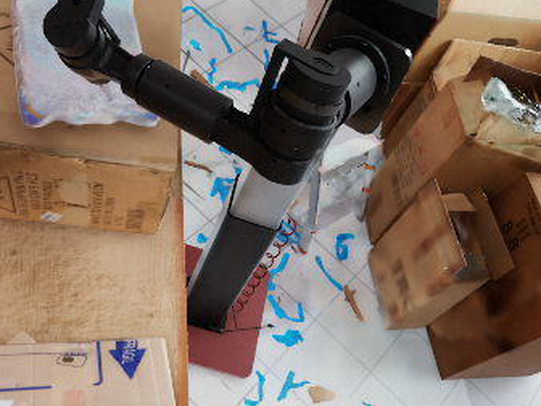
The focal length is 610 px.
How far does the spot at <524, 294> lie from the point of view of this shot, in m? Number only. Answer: 2.1
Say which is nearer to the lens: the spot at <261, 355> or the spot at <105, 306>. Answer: spot at <105, 306>
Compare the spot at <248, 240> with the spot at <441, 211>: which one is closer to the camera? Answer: spot at <248, 240>
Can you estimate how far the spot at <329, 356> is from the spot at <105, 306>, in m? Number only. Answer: 1.3
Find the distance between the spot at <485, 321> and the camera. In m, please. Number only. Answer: 2.2
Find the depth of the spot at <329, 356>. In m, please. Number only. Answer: 2.4
